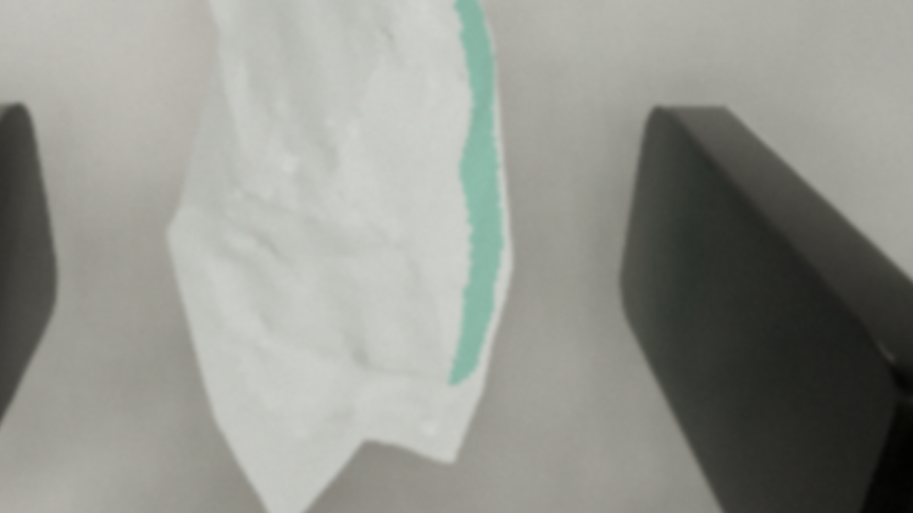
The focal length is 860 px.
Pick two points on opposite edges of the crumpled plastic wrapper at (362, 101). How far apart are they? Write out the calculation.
True size ~ 3.0 cm
Edges: (207, 88), (499, 114)
Size in pixels = sqrt((499 - 207)**2 + (114 - 88)**2) = 293 px
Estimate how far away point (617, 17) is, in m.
0.090
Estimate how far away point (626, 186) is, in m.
0.098
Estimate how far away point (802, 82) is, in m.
0.093
